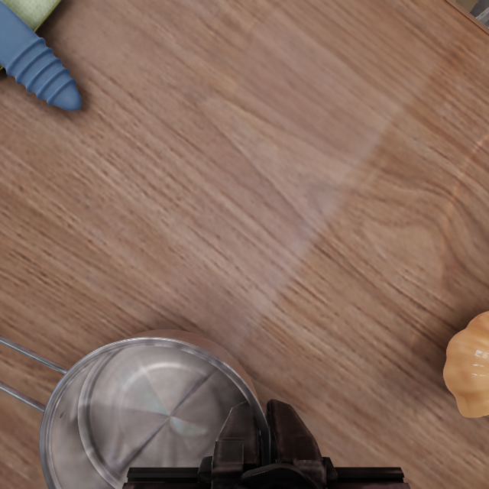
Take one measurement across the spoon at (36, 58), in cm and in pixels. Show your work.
Physical size ≈ 2.3 cm
Endpoints: (16, 82), (47, 46)
Apparent size = √((47 - 16)² + (82 - 46)²) = 48 px
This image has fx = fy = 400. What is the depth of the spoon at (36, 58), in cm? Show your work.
Depth = focal length · physical size / apparent size = 400 · 2.3 / 48 = 19.2 cm
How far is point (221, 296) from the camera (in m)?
0.21
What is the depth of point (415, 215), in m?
0.21
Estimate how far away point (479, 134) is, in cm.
20.7
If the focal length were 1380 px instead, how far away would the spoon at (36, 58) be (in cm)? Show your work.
Depth = focal length · physical size / apparent size = 1380 · 2.3 / 48 = 66.1 cm
